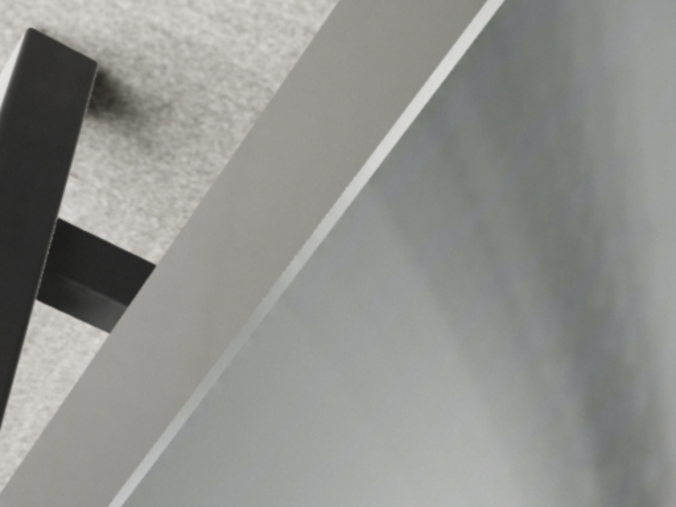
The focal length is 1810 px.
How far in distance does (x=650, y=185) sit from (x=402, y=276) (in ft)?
0.05

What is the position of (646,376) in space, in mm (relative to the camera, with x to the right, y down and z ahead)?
(17, 7, 102)

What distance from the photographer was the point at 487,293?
99mm

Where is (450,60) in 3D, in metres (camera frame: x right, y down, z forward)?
(0.006, -0.009, 0.090)

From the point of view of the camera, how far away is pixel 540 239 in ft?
0.32

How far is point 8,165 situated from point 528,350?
774 millimetres

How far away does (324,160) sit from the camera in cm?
10.2

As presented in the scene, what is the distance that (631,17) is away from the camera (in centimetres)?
8.8

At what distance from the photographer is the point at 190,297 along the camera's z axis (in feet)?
0.38

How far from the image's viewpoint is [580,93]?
3.56 inches

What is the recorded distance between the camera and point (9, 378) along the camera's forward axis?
2.495 feet

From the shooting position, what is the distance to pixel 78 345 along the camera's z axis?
1.08 metres

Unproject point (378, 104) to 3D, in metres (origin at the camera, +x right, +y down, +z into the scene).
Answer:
(0.002, -0.008, 0.097)

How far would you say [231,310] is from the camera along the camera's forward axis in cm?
10.5
